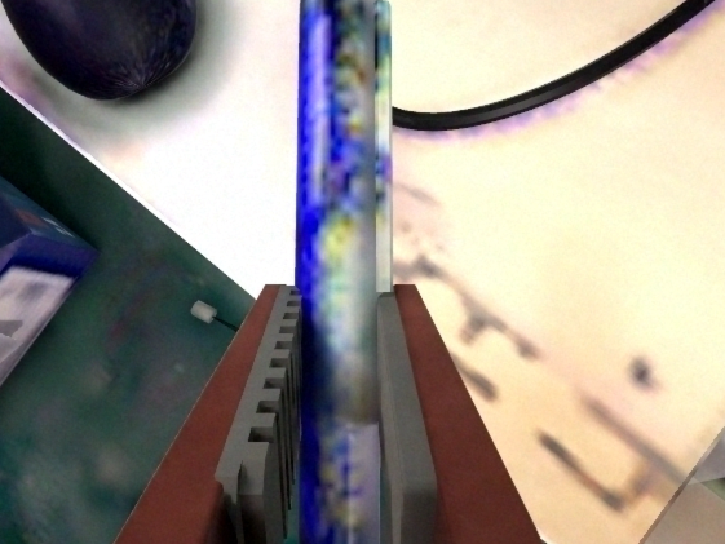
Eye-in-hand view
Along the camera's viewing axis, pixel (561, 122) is six inches out.
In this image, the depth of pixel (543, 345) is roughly five inches.
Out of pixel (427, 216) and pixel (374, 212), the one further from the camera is pixel (427, 216).
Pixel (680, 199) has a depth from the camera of five inches.
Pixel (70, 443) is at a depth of eight inches.
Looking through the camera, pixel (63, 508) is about eight inches away.
